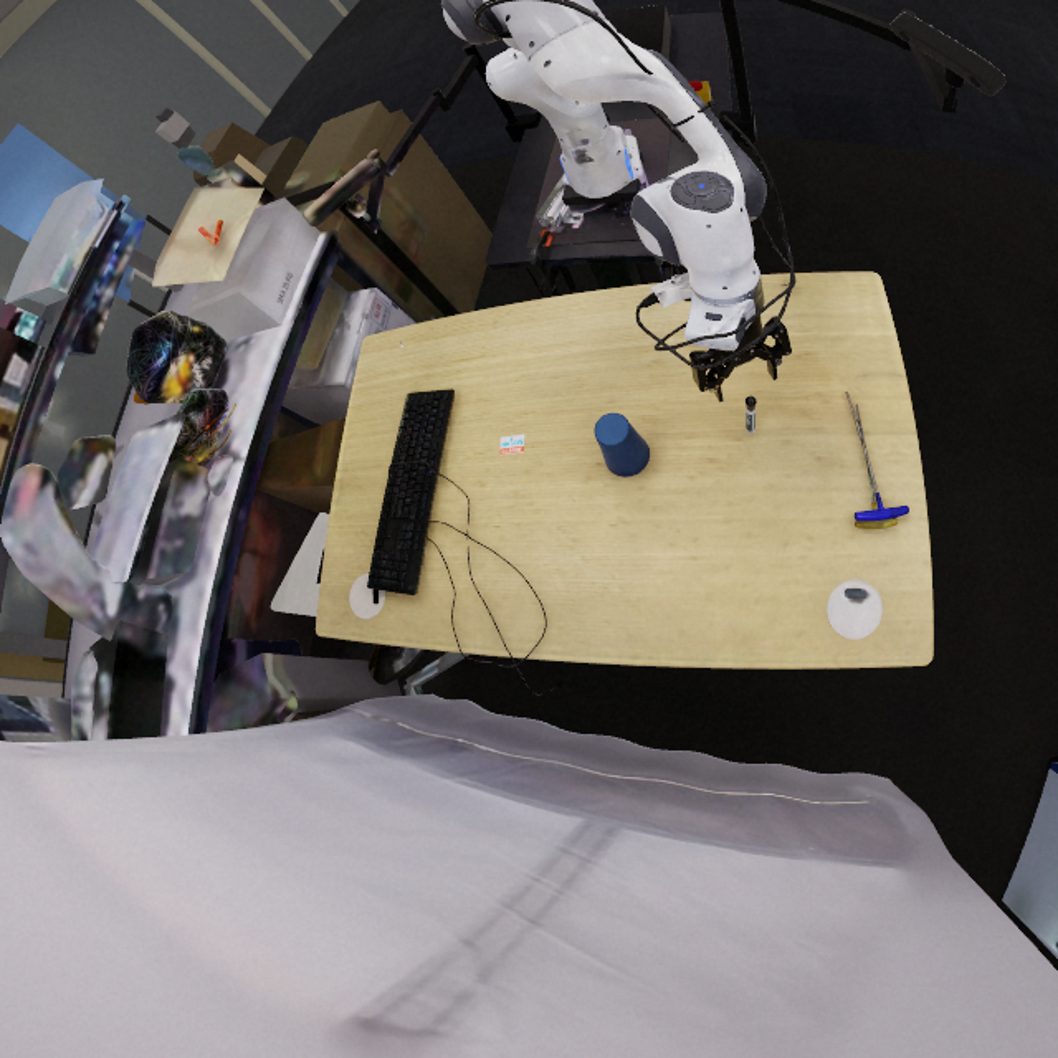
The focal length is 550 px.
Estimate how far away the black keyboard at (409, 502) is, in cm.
117.8
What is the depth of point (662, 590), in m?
0.90
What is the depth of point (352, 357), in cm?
142.5
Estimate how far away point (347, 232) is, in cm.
141.1
